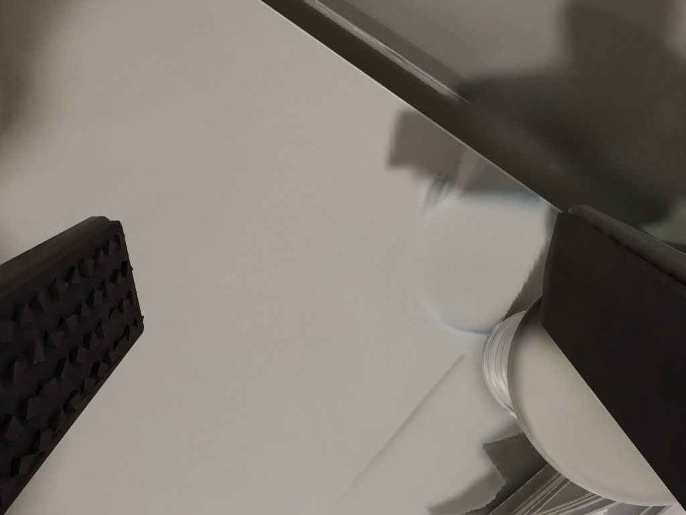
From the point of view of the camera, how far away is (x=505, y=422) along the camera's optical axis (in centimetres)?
20.4

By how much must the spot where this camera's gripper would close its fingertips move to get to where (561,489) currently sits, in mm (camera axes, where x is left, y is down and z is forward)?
(-81, 82, 75)

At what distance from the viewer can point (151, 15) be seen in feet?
0.981

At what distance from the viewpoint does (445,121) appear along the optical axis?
338 mm

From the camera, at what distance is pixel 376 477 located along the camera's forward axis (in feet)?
0.695

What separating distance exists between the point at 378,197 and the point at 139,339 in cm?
15.5

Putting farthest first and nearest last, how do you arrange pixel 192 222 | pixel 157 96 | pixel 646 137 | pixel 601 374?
pixel 157 96 → pixel 192 222 → pixel 646 137 → pixel 601 374

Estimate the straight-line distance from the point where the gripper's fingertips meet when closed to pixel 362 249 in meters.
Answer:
0.144

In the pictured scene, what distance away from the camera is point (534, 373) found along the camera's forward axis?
11.0cm

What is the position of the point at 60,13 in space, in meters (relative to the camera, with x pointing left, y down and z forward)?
(0.199, -0.172, 0.318)

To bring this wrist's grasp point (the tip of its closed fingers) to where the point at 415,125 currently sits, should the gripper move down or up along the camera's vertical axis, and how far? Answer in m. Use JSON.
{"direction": "up", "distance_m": 0.074}

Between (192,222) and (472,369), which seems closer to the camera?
(472,369)

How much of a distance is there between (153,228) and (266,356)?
0.104 m

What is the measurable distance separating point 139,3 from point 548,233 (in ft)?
0.974

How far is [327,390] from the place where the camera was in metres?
0.225

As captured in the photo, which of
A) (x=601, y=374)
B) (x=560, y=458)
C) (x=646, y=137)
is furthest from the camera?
(x=646, y=137)

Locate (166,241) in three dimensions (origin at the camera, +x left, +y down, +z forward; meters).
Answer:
(0.103, -0.010, 0.263)

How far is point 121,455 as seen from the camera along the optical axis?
0.798ft

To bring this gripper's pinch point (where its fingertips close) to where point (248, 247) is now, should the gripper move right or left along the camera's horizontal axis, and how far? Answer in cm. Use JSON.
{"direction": "left", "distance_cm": 5.1}

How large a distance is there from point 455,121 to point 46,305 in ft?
1.002

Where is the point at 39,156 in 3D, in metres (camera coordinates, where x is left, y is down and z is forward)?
(0.199, -0.066, 0.297)

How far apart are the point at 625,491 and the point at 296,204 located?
0.624 ft

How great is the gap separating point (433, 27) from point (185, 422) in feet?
0.820

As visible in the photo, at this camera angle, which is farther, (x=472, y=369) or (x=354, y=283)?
(x=354, y=283)

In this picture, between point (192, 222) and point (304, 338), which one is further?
point (192, 222)

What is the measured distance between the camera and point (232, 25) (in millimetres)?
282

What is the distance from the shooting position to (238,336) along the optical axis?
24.1 centimetres
